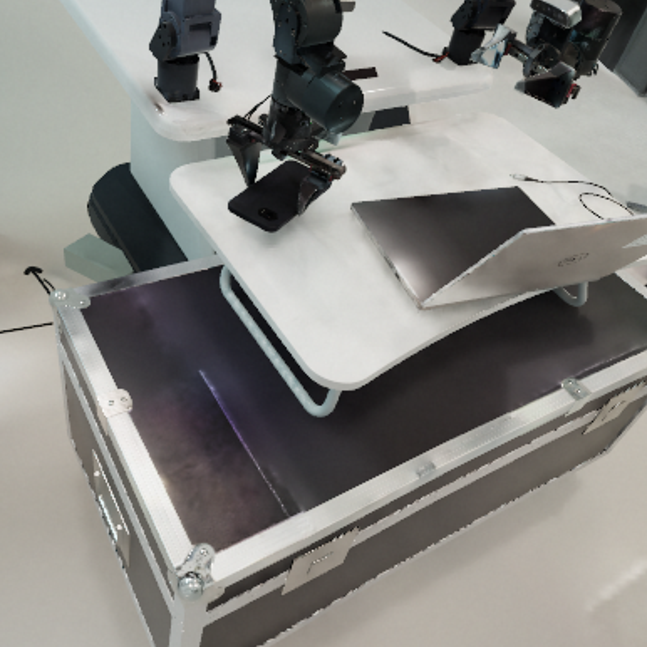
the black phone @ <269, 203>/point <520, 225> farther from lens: Point <520, 225>.
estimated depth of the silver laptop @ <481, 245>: 0.982 meters.
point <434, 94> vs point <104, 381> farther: Point <434, 94>.
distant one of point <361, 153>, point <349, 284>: Point <361, 153>.
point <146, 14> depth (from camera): 1.166 meters.
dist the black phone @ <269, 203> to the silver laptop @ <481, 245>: 0.323 meters.
